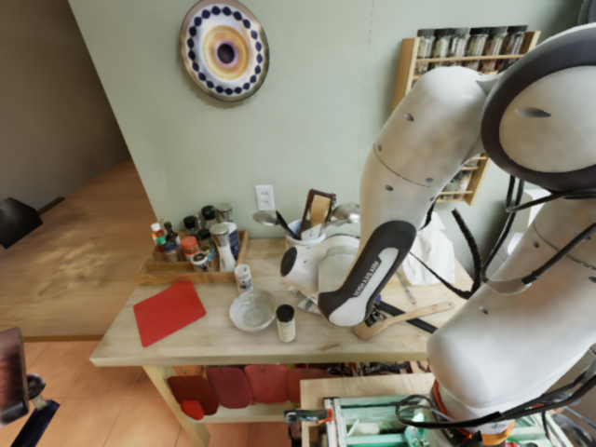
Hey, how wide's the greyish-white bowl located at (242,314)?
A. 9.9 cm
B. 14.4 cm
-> B
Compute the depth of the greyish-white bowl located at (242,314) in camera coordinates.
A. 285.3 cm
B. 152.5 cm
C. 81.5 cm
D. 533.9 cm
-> C
